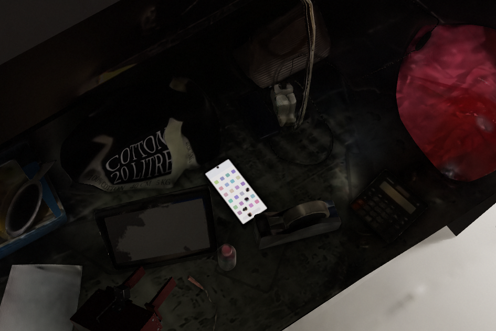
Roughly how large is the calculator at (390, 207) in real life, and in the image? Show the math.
Real size: about 12.9 cm
Edges: (368, 185), (408, 225)
Size in the image = sqrt((408 - 368)^2 + (225 - 185)^2) = 57 px
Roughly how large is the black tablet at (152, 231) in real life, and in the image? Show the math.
Real size: about 24.9 cm
Edges: (104, 242), (214, 217)
Size in the image = sqrt((214 - 104)^2 + (242 - 217)^2) = 113 px
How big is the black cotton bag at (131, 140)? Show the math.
Real size: about 39.1 cm
Edges: (59, 156), (219, 121)
Size in the image = sqrt((219 - 59)^2 + (156 - 121)^2) = 164 px
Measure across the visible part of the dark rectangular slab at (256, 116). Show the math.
Real size: about 6.5 cm
Edges: (247, 122), (269, 109)
Size in the image = sqrt((269 - 247)^2 + (122 - 109)^2) = 26 px
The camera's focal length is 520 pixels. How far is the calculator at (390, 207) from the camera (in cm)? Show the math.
Distance = focal length * real size / size in the image = 520 * 12.9 / 57 = 117.7 cm
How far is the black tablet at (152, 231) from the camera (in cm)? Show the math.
Distance = focal length * real size / size in the image = 520 * 24.9 / 113 = 114.6 cm
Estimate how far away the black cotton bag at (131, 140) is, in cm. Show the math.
Distance = focal length * real size / size in the image = 520 * 39.1 / 164 = 124.0 cm
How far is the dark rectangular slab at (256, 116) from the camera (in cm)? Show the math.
Distance = focal length * real size / size in the image = 520 * 6.5 / 26 = 130.0 cm
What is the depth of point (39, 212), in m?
1.227
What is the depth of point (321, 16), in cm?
140.0
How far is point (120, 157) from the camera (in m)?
1.178
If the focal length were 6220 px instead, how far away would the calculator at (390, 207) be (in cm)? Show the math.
Distance = focal length * real size / size in the image = 6220 * 12.9 / 57 = 1407.7 cm
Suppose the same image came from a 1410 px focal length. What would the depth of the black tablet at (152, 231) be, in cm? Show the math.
Distance = focal length * real size / size in the image = 1410 * 24.9 / 113 = 310.7 cm
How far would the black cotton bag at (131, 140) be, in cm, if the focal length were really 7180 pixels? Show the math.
Distance = focal length * real size / size in the image = 7180 * 39.1 / 164 = 1711.8 cm
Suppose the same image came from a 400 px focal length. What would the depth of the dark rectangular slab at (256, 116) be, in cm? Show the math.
Distance = focal length * real size / size in the image = 400 * 6.5 / 26 = 100.0 cm
